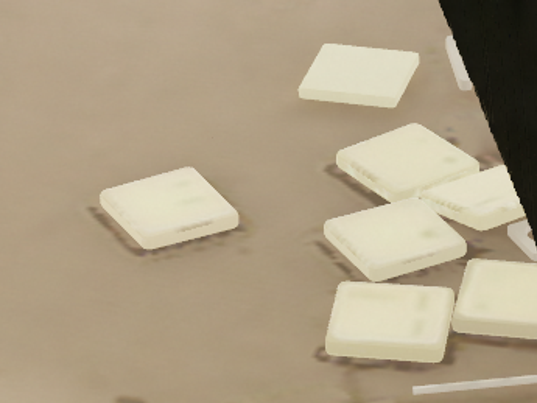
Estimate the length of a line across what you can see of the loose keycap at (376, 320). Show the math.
Actual size ≈ 1.5 cm
Endpoints: (331, 317), (449, 325)
Apparent size = √((449 − 331)² + (325 − 317)²) = 118 px
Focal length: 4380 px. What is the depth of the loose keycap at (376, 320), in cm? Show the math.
Distance from the camera = focal length × actual size ÷ apparent size = 4380 × 1.5 ÷ 118 = 55.7 cm
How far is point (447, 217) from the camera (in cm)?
57.5
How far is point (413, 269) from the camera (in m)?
0.56
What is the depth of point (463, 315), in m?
0.55
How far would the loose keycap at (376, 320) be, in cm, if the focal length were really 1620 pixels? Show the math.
Distance from the camera = focal length × actual size ÷ apparent size = 1620 × 1.5 ÷ 118 = 20.6 cm
